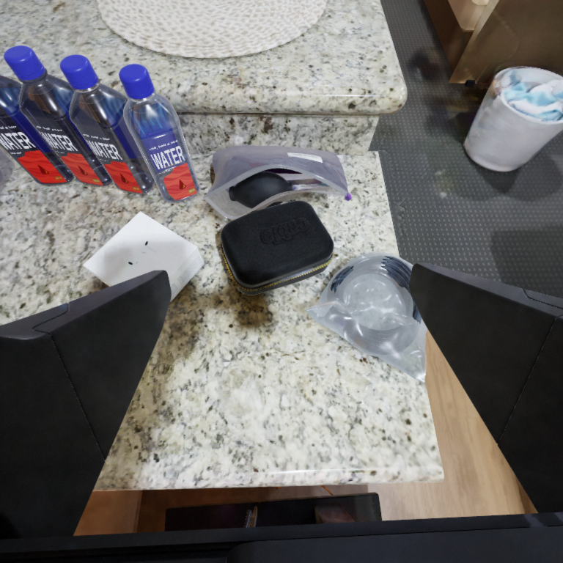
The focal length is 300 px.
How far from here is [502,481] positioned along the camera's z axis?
105.9 centimetres

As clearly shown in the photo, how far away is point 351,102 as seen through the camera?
425 millimetres

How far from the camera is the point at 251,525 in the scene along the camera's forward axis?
45.1 centimetres

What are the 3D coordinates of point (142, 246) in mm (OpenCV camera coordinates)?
(-176, -44, 385)

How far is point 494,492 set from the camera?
3.433 ft

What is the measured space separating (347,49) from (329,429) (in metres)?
0.53

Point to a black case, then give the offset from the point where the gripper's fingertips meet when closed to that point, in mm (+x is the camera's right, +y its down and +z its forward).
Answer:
(261, 258), offset (-28, -28, 257)

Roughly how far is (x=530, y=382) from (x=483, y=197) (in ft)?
6.17

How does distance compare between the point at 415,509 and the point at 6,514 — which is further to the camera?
the point at 415,509

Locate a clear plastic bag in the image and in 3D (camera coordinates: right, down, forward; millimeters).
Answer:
(373, 318), at (111, 45, 366)

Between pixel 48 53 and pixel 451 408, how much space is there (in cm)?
146.3

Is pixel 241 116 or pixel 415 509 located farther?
pixel 415 509

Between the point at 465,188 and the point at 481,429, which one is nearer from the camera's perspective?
the point at 481,429

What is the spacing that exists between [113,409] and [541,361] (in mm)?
97

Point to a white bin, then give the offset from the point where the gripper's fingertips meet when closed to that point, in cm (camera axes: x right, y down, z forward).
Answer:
(521,124), offset (110.7, -72.4, 129.3)

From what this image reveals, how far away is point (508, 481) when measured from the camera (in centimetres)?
106.1

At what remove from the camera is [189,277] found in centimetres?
41.2

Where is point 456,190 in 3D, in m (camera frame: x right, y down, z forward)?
(0.925, -0.483, 1.604)

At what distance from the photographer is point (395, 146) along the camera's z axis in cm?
172.9

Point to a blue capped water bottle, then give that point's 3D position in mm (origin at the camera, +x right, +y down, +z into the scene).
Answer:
[171, 181], at (-154, -141, 426)

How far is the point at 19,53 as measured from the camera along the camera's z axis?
1.075 ft
